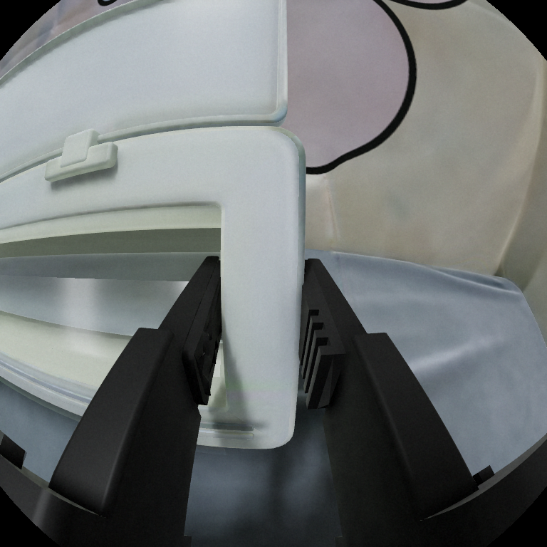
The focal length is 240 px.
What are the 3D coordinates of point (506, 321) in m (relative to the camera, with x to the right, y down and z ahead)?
(0.272, 0.056, 0.179)

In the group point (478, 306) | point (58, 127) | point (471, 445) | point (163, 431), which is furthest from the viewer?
point (478, 306)

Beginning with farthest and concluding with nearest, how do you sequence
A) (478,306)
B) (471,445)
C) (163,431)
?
(478,306) > (471,445) > (163,431)

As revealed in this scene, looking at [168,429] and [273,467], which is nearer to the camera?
[168,429]

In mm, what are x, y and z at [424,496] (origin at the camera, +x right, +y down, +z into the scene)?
(13, 19, 11)

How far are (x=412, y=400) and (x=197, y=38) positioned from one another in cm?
10.0

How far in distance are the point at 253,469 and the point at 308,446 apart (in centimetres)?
3.5

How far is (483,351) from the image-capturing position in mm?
156

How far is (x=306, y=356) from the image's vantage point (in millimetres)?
45

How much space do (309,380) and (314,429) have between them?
0.374 ft

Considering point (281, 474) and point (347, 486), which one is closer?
point (347, 486)

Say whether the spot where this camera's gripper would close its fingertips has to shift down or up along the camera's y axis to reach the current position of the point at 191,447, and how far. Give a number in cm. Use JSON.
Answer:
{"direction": "down", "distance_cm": 2.8}

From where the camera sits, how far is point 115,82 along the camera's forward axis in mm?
46

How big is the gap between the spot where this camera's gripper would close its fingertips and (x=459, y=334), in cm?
21.2

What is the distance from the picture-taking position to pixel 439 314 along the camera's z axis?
0.19 m

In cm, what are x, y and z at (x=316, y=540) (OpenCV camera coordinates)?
(2.5, 15.4, 7.3)

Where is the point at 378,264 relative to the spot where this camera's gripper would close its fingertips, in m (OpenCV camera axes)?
(0.110, -0.012, 0.157)

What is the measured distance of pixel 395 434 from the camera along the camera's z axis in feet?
0.06

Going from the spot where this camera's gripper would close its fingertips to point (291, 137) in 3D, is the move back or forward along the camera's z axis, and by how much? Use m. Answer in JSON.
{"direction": "back", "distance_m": 0.021}

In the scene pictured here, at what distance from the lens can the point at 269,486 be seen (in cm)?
10.0

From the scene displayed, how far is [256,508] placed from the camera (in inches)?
3.50

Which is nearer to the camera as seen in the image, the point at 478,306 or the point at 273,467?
the point at 273,467

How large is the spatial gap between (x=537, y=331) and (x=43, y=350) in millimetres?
460

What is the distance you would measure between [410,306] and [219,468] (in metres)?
0.20

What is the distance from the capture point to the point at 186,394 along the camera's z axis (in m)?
0.03

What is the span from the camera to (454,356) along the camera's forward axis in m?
0.16

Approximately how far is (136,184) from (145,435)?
0.05m
